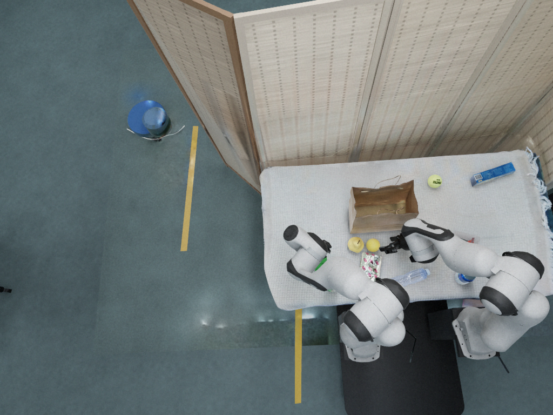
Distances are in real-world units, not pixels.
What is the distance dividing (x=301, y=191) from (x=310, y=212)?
0.126 meters

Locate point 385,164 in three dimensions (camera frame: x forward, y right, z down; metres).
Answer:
(2.094, 0.568, -0.227)

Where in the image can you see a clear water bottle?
(406, 279)

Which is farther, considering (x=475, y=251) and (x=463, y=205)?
(x=463, y=205)

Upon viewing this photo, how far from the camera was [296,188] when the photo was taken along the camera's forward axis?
2091mm

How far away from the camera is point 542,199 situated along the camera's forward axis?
197.3cm

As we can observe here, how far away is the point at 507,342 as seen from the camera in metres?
1.413

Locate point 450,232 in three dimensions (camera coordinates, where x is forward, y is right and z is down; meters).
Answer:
(1.409, 0.610, 0.088)

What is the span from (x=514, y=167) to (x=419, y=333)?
41.71 inches

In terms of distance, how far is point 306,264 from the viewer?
1.504 meters

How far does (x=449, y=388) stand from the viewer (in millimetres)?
2252

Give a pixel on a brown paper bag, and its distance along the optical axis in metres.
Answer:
[371, 215], 1.737 metres

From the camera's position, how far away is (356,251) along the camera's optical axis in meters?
1.916

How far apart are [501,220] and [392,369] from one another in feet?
3.378

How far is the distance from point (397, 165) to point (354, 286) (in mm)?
1070

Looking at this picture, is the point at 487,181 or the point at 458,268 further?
the point at 487,181

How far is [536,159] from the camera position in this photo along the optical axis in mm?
2040

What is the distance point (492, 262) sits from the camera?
124.4cm

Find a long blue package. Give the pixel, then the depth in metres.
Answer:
(492,174), 1.982 metres

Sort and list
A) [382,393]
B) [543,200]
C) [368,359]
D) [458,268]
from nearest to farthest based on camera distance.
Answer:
[458,268], [368,359], [543,200], [382,393]
